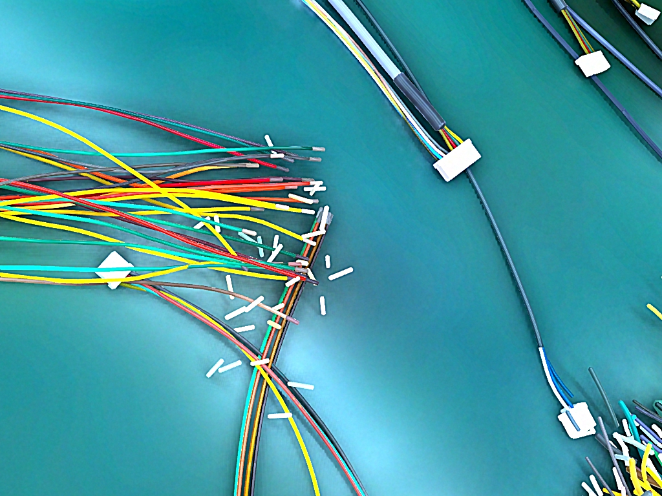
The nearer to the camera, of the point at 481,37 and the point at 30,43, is the point at 30,43.
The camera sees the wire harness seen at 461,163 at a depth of 14 inches.
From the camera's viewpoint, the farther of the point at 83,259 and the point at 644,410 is the point at 644,410.
